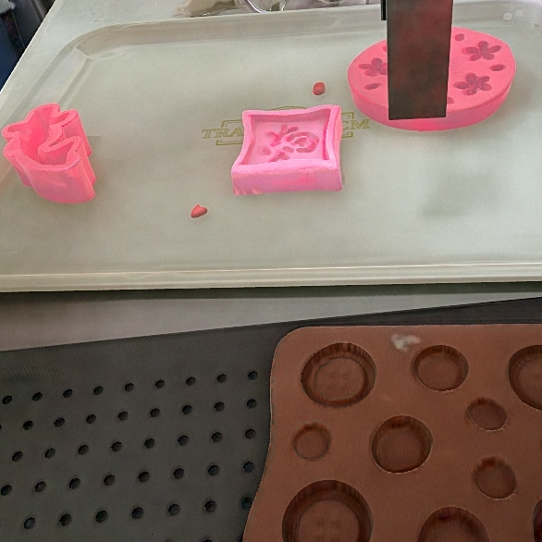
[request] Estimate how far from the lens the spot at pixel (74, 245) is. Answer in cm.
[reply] 34.8 cm
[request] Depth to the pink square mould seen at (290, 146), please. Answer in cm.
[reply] 35.8 cm
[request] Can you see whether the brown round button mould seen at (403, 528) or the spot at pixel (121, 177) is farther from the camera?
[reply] the spot at pixel (121, 177)
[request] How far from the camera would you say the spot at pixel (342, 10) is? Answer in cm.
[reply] 46.5 cm
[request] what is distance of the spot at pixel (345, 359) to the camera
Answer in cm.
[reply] 26.8 cm
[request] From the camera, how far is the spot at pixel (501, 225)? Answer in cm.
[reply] 30.6 cm
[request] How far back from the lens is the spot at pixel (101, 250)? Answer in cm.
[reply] 34.2 cm
